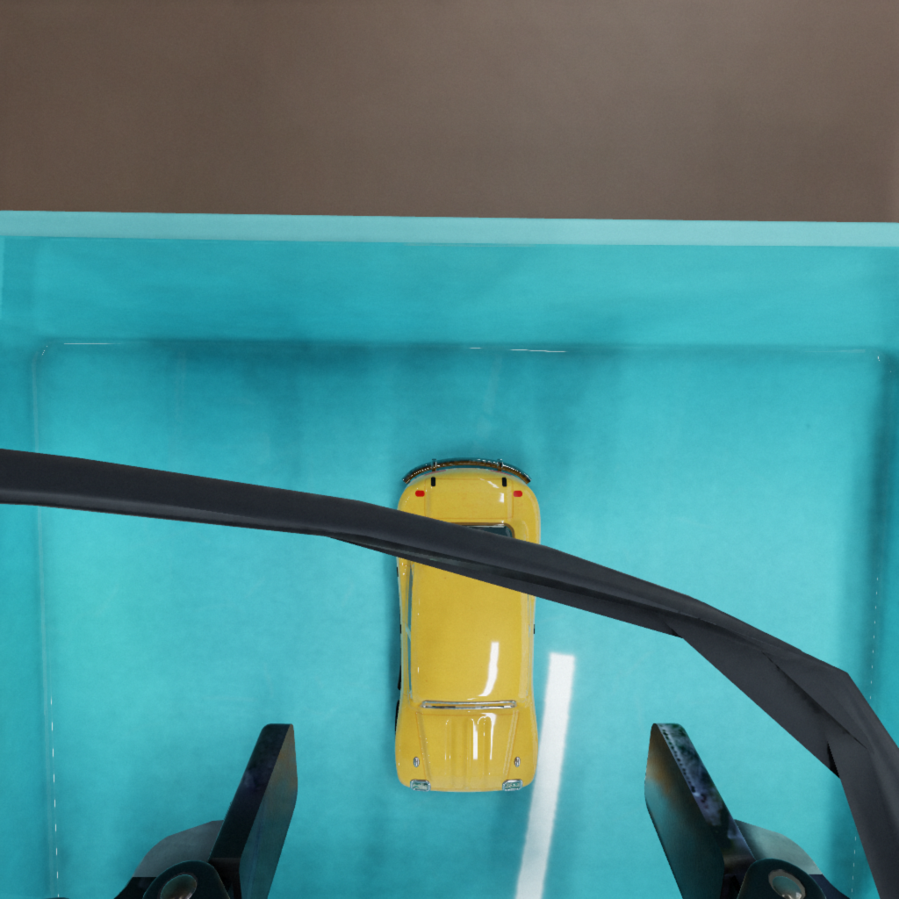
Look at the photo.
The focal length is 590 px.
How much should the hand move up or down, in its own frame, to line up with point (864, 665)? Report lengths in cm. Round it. The gripper's vertical error to point (864, 665), expressed in its own frame, is 2 centimeters down.
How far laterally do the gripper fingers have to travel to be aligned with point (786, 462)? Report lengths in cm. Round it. 11 centimeters to the right to line up with point (786, 462).
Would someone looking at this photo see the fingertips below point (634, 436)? Yes.
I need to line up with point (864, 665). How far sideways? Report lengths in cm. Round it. My estimate is 15 centimeters to the right.
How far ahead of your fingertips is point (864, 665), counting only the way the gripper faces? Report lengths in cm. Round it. 6 centimeters in the pointing direction.
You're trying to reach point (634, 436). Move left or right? Right, that's it.
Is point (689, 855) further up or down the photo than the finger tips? In the photo, point (689, 855) appears further down.
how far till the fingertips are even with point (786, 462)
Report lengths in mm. I'd say 68 millimeters.
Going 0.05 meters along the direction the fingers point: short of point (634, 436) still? yes
